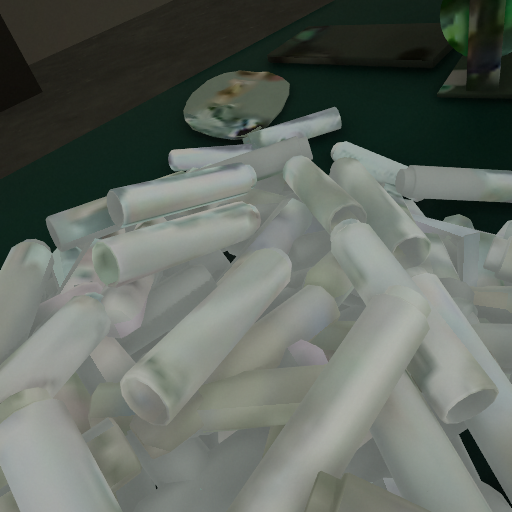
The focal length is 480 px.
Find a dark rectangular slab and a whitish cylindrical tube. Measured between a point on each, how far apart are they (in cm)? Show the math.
Dark rectangular slab: pixel (404, 44), depth ≈ 47.6 cm
Whitish cylindrical tube: pixel (192, 340), depth ≈ 13.9 cm
Gap across the image ≈ 28.8 cm
Depth gap = 47.6 − 13.9 = 33.7 cm
Straight-line distance = √(gap across the image² + depth gap²) = √(28.8² + 33.7²) = 44.3 cm
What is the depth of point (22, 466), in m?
0.106
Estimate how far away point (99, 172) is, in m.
0.450
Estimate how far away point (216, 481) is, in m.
0.137
